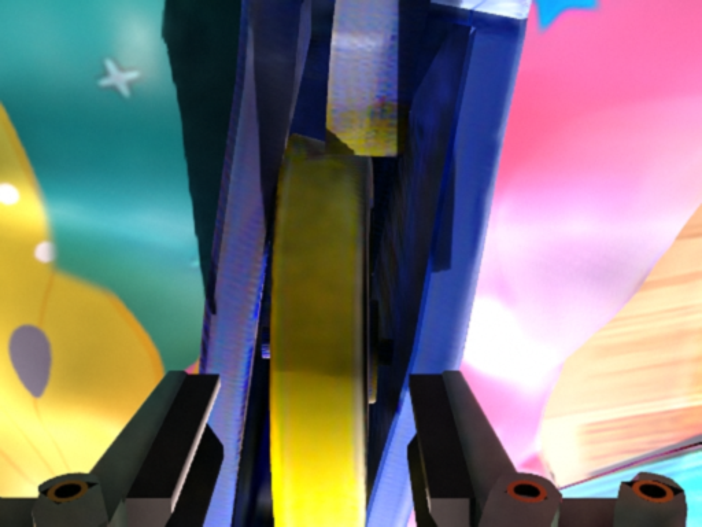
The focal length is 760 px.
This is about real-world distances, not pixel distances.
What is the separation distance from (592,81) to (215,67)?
11.6 centimetres

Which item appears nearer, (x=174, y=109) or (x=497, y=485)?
(x=497, y=485)

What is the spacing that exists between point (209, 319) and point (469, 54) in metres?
0.085

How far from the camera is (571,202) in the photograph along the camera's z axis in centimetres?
25.6

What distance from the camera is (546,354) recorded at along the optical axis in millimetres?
289

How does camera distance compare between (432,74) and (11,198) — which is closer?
(432,74)

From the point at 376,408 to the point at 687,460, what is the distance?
0.647 feet

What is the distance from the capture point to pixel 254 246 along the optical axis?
0.572 ft

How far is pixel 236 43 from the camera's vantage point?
23.0 centimetres

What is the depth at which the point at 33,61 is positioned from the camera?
0.236 m

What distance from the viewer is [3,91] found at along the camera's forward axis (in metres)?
0.241

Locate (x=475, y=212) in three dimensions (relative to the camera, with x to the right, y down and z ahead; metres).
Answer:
(0.029, -0.012, 0.176)

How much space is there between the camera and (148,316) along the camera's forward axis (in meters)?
0.274

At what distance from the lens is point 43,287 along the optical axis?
26.3cm

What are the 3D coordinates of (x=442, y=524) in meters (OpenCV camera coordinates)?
(0.015, 0.044, 0.128)

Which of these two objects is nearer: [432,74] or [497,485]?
[497,485]

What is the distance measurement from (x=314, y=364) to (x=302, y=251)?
2.4 cm
